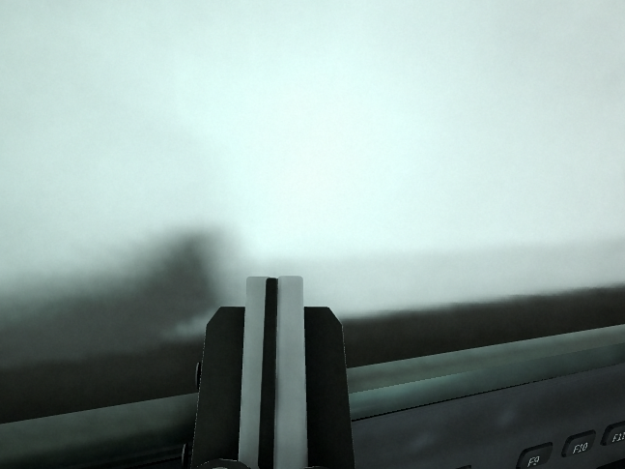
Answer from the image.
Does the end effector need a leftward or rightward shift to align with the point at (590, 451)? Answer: Right for the point at (590, 451).
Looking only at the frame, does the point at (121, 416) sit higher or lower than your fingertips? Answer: The point at (121, 416) is lower in the frame.
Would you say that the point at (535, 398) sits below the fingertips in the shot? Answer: Yes.
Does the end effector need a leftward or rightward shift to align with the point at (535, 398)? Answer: Right for the point at (535, 398).
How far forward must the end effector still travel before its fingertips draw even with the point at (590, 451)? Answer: Approximately 0.02 meters.
